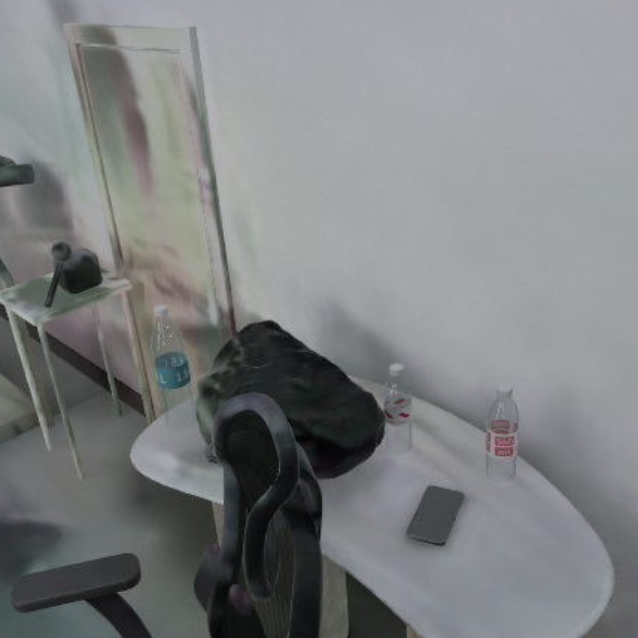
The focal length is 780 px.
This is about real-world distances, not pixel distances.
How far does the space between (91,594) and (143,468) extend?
0.341 meters

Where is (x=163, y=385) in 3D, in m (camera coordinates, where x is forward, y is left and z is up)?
(1.807, 0.367, -0.160)

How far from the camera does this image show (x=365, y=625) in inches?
88.59

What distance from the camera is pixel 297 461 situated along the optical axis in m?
1.067

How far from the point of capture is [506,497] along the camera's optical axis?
1.572 meters

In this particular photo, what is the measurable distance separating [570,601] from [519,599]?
0.082 meters

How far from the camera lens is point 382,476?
1657mm

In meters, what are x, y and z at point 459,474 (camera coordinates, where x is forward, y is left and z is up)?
(1.645, -0.294, -0.332)

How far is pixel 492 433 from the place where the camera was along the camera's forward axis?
156.3cm

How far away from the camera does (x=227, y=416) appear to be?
1.251 meters

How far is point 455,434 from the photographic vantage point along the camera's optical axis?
1.777 meters

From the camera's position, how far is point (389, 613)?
2.286 m

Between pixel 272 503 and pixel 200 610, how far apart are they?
150.3 cm
